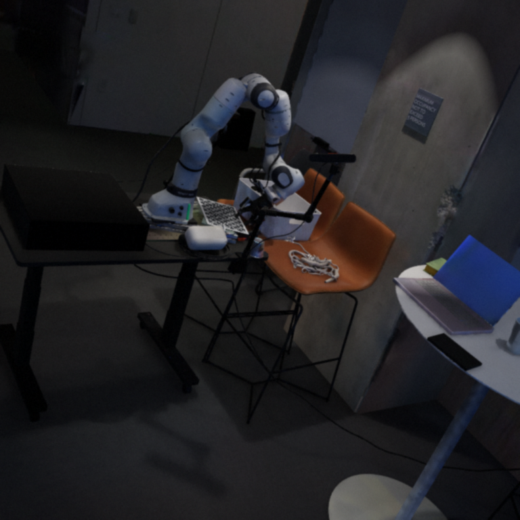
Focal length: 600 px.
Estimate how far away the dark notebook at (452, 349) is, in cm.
175.3
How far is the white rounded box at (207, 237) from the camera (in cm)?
247.5
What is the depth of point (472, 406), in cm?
216.3
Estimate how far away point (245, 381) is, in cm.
306.7
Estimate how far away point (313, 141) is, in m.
4.293
